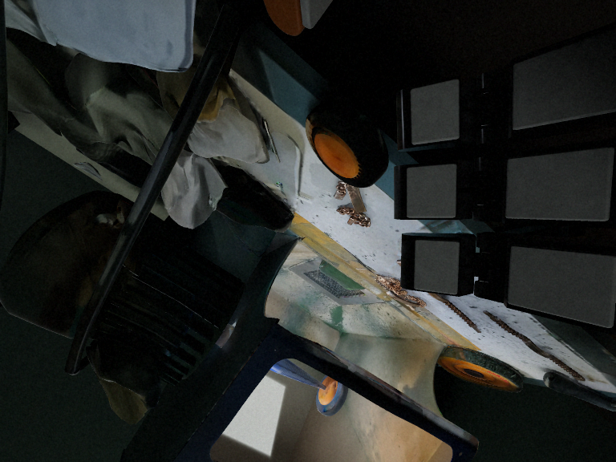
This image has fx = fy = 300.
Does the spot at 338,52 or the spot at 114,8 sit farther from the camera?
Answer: The spot at 338,52
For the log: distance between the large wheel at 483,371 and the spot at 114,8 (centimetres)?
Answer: 67.9 centimeters
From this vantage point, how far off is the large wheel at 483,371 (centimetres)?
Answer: 52.6 centimeters
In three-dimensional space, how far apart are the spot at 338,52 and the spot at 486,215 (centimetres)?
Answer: 37.2 centimeters
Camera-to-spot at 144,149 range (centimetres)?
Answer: 32.4 centimeters
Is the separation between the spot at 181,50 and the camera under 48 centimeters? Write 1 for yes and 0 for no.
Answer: 1
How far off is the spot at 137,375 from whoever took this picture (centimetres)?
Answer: 33.2 centimeters
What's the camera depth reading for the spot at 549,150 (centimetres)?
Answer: 11.7 centimeters
